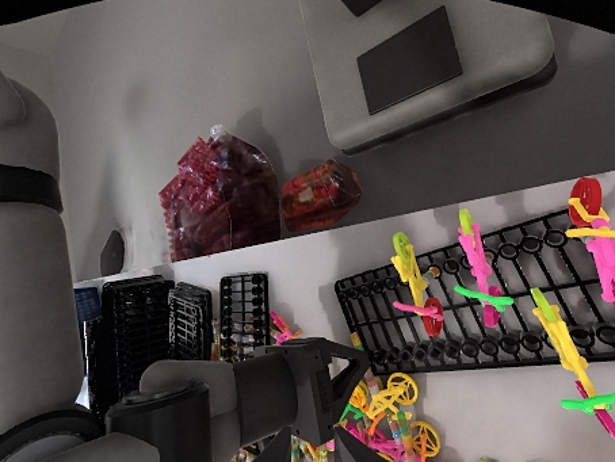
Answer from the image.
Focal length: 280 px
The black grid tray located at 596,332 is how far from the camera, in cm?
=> 21.0
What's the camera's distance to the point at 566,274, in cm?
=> 22.2
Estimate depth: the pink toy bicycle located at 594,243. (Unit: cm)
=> 16.3
